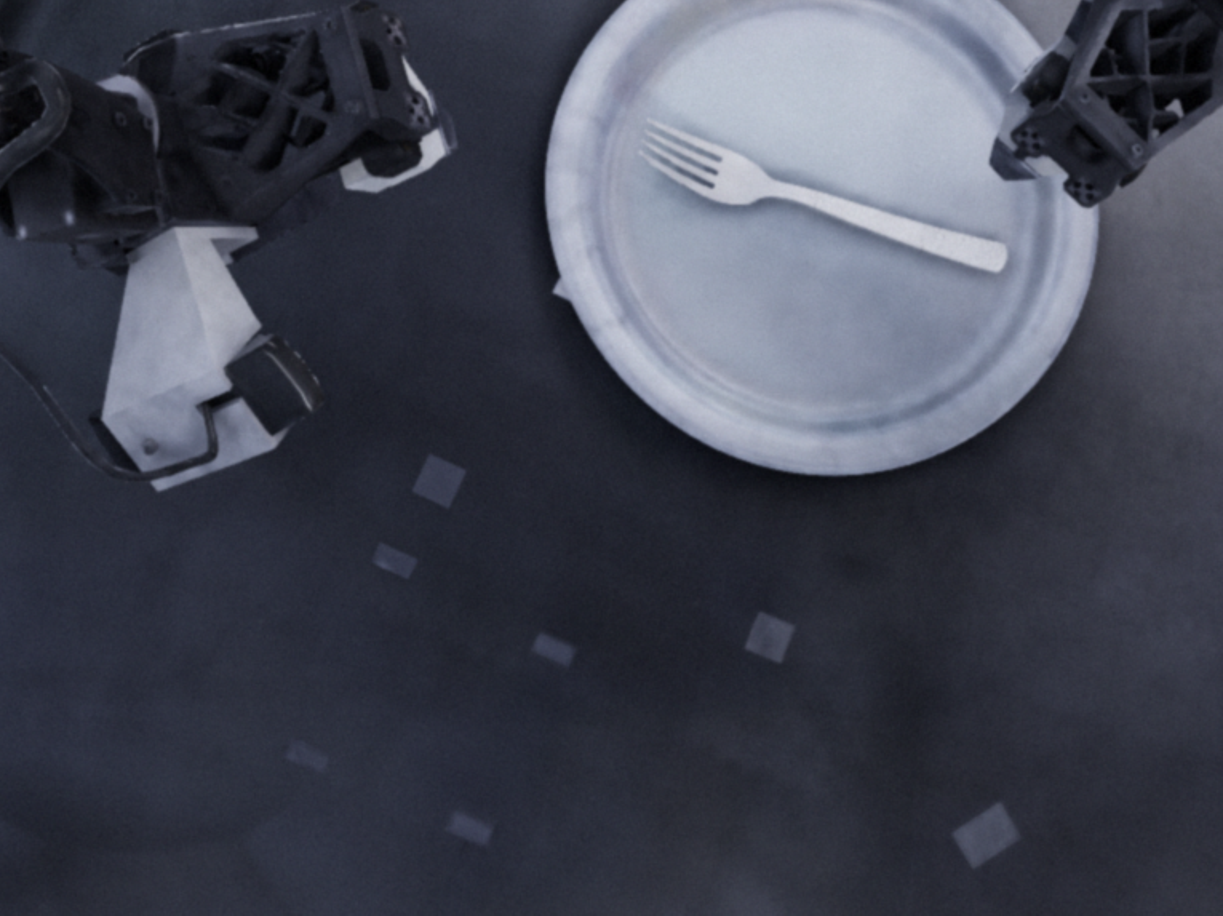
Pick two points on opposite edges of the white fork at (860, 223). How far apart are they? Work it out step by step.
Actual size: about 17.7 cm
Endpoints: (650, 149), (997, 271)
Size in the image = sqrt((997 - 650)^2 + (271 - 149)^2) = 368 px
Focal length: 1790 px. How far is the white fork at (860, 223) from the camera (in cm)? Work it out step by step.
Distance from the camera = focal length * actual size / size in the image = 1790 * 17.7 / 368 = 86.1 cm
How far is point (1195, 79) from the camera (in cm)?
69.5
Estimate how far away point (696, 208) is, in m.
0.857
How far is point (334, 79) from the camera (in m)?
0.596
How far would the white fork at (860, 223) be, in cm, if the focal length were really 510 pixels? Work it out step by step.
Distance from the camera = focal length * actual size / size in the image = 510 * 17.7 / 368 = 24.5 cm
